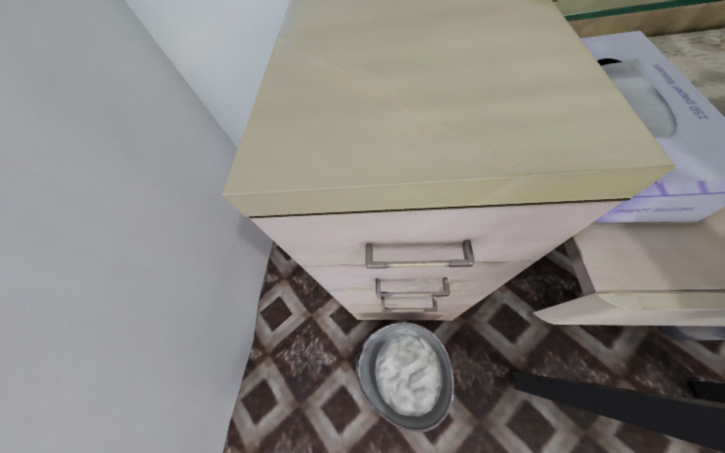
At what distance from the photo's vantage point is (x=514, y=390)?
72.7 centimetres

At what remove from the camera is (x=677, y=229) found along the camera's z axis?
0.234 m

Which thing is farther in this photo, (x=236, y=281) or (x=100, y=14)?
(x=236, y=281)

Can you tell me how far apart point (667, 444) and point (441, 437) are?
1.889 ft

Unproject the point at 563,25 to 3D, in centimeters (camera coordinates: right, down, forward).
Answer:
(19.5, -19.6, 23.6)

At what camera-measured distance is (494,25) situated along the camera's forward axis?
0.251 m

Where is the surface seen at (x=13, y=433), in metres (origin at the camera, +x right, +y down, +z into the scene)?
(-0.489, 0.290, 0.340)

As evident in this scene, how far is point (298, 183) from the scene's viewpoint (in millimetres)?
186

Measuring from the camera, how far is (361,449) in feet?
2.326

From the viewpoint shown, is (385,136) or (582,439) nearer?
(385,136)

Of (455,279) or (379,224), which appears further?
(455,279)

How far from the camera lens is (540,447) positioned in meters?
0.662

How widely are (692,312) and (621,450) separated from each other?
2.532ft

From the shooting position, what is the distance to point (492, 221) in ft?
0.712

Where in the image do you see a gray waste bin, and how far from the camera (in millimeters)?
[411,372], 624 millimeters

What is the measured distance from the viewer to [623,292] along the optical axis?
0.215 meters

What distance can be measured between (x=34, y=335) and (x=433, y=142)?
24.18 inches

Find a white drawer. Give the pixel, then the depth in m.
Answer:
(330, 243), 0.270 m

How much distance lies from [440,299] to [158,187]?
26.65 inches
